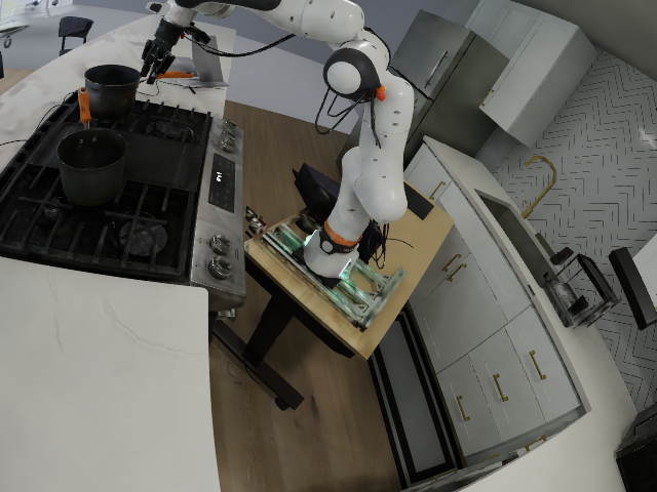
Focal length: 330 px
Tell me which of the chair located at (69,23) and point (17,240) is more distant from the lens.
chair located at (69,23)
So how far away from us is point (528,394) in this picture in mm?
1203
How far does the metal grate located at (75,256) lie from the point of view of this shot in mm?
512
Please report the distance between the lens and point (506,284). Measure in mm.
1453
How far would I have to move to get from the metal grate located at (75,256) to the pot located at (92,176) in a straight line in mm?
165
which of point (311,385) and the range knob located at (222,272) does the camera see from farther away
point (311,385)
